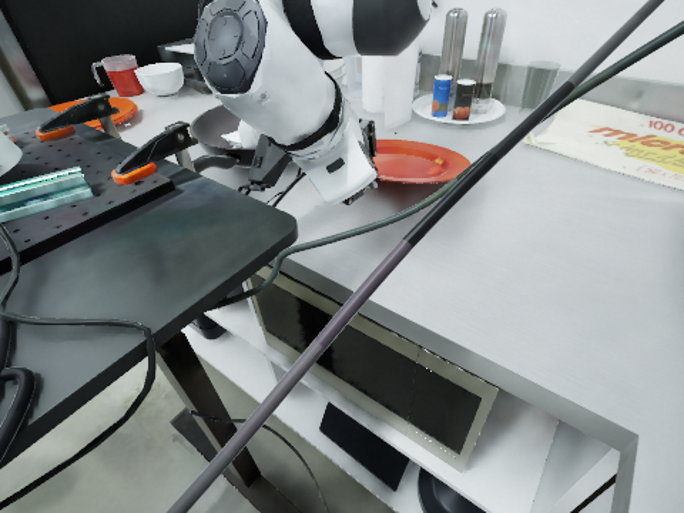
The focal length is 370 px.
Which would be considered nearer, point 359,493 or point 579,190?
point 579,190

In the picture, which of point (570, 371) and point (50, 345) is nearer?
point (50, 345)

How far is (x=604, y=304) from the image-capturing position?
436 mm

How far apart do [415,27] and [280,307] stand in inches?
22.11

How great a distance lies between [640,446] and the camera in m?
0.31

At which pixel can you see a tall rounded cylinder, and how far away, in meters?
(483, 73), 0.853 meters

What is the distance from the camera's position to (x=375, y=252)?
1.744ft

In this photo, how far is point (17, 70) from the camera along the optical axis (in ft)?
3.48

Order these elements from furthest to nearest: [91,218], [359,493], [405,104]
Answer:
[359,493], [405,104], [91,218]

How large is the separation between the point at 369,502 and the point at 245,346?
0.66m

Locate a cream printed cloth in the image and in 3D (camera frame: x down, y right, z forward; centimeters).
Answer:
(607,131), at (-27.8, 59.2, 79.6)

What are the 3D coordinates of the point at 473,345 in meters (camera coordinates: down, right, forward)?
(0.099, 0.147, 0.403)

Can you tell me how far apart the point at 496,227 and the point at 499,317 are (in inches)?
7.29

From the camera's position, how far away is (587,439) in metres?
0.48

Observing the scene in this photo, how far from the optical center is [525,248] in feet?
1.71

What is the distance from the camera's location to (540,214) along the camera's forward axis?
58.3cm

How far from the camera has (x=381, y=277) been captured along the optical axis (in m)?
0.10

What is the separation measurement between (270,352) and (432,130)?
665 millimetres

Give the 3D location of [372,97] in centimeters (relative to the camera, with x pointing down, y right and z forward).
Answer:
(-40.7, 8.0, 93.5)
